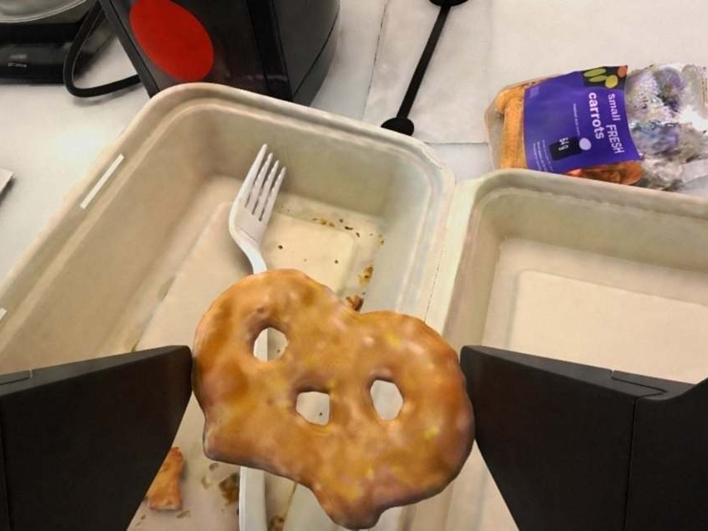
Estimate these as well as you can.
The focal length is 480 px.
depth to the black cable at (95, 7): 37 cm.
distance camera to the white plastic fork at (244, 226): 24 cm.
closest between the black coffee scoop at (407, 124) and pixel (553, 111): Pixel (553, 111).
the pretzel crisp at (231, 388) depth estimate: 10 cm.
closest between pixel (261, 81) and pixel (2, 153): Pixel (261, 81).
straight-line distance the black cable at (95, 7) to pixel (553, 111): 35 cm.
